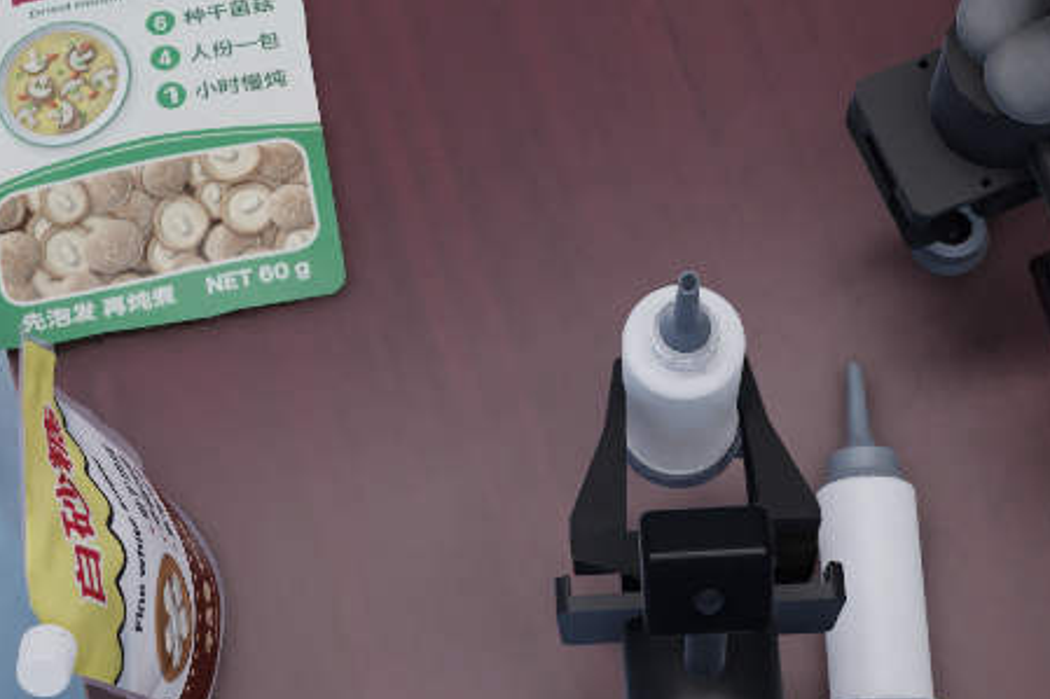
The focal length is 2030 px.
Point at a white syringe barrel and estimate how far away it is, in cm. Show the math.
Pixel: (681, 431)
Endpoints: (624, 379), (741, 379)
Apparent size = 741 - 624 = 117 px
Physical size ~ 4.2 cm
Distance = focal length * physical size / apparent size = 2030 * 4.2 / 117 = 72.9 cm
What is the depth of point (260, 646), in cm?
93.7
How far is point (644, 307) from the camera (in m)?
0.724
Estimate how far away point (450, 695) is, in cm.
92.2
